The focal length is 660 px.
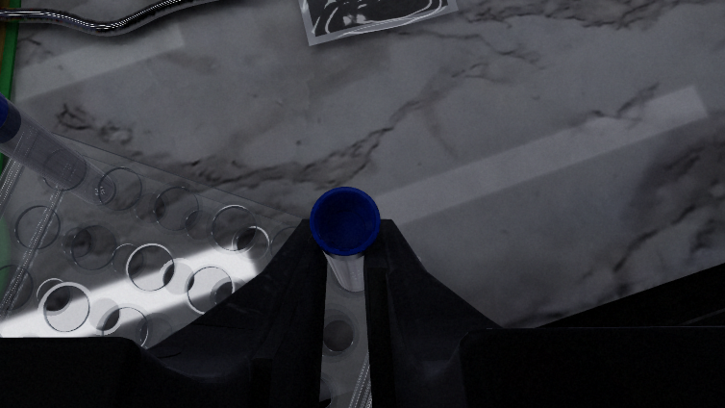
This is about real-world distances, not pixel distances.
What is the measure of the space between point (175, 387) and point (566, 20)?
0.232 metres

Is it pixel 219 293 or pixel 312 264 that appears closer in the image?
pixel 312 264

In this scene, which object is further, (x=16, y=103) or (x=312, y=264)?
(x=16, y=103)

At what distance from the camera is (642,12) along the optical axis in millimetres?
243

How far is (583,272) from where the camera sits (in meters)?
0.223

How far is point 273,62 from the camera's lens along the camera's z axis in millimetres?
244

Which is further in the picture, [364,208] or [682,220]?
[682,220]

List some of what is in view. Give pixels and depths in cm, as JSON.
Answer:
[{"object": "silver metal utensil", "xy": [128, 21], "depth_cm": 24.0}, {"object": "blue-capped test tube", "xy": [60, 165], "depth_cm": 18.8}]

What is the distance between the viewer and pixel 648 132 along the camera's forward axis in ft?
0.764

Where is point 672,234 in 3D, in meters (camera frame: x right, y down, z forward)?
(0.105, 0.010, 0.224)

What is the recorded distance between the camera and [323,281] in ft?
0.467

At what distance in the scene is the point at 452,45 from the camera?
243 mm

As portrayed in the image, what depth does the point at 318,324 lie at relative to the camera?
132 mm

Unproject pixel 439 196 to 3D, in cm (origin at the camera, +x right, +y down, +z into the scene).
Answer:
(2.7, -0.3, 23.0)

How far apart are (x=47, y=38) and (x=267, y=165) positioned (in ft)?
0.326

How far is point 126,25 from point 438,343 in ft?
0.669

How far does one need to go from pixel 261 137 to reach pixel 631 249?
0.134 meters

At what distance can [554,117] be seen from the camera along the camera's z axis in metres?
0.235
